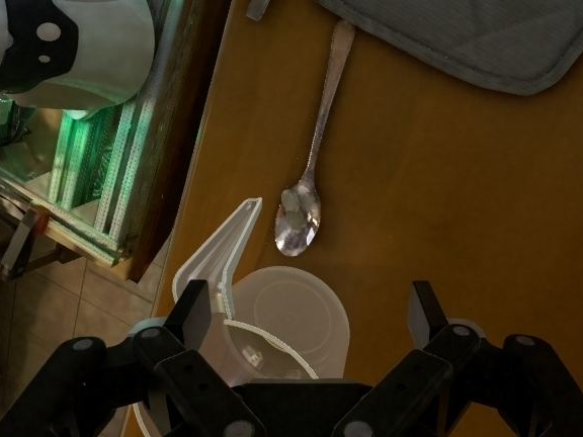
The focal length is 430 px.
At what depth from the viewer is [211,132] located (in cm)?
34.6

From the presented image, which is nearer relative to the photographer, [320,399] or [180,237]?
[320,399]

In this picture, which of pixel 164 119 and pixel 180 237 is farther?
pixel 164 119

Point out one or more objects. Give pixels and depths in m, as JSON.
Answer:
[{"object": "metal spoon", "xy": [287, 240], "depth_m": 0.336}]

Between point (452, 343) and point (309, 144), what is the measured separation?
219 mm

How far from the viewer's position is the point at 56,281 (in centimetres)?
178.3

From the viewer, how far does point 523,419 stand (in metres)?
0.126

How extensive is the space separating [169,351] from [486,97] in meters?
0.249

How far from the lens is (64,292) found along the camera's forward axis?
178.5cm

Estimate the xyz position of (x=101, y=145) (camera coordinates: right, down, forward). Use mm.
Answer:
(-231, -90, 539)

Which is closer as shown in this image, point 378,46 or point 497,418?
point 378,46

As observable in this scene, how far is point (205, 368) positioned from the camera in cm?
11.5

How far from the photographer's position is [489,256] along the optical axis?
300 mm

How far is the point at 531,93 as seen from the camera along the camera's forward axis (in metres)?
0.255

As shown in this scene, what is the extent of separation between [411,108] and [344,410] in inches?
9.14

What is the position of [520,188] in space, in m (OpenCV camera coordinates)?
(0.157, -0.020, 0.280)

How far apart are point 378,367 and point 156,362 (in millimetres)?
270

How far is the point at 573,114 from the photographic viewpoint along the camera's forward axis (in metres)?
0.258
